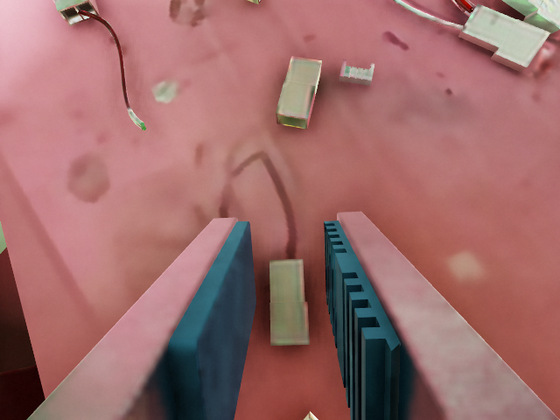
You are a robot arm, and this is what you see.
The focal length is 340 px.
From the fingertips, the distance to the connector at (86, 10) comes to 13.7 cm.
The small plastic bracket at (358, 73) lies ahead of the gripper tips, along the gripper axis, by 5.3 cm.
In the plane perpendicular to the gripper's axis, the tool must move to align with the socket housing at (284, 311) by 0.1 cm left and 2.0 cm down.
